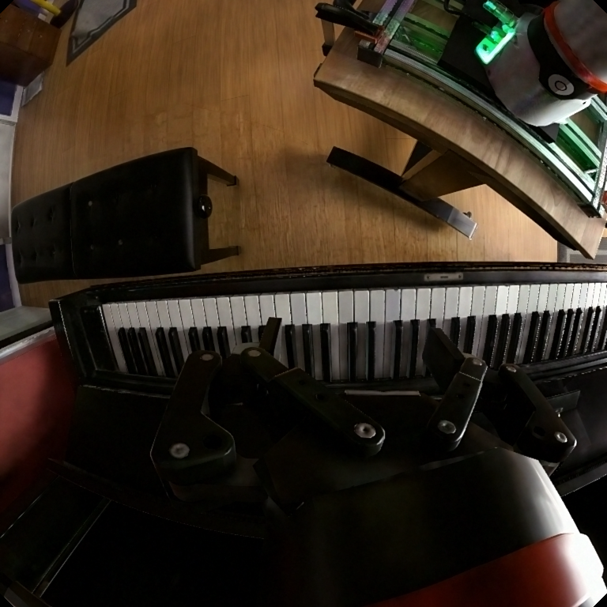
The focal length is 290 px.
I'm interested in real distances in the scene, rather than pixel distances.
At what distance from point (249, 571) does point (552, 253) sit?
1.602m

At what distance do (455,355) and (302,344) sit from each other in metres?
0.332

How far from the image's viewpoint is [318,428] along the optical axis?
8.1 cm

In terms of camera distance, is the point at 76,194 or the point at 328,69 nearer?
the point at 328,69

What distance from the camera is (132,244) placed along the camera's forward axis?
71.0 cm

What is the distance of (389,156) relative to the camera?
40.50 inches

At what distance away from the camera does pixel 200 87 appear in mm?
1019

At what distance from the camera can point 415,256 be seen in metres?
1.112

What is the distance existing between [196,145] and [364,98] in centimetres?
101.4

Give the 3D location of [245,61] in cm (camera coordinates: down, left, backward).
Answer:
(-110.1, 26.4, -97.2)

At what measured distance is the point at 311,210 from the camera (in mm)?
1115

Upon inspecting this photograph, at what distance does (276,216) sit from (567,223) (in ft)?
3.284

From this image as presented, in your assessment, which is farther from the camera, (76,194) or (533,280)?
(76,194)

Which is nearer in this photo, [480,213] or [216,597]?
[216,597]

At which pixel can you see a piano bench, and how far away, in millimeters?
(114, 232), 711 millimeters

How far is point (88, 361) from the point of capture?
0.491 meters

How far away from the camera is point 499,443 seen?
2.84 inches

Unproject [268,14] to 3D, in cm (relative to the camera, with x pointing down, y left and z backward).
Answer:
(-139.7, 17.0, -89.1)
